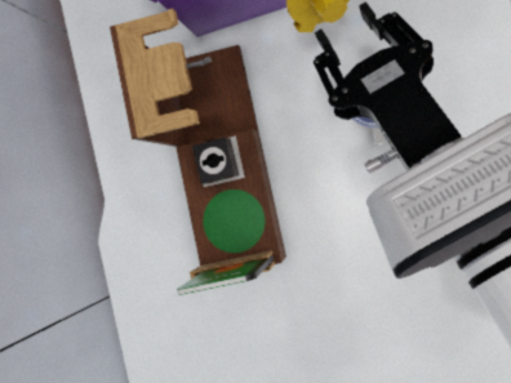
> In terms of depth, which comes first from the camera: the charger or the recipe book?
The recipe book
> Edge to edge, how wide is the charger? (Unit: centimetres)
4.3cm
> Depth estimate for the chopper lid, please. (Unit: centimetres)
39.5cm
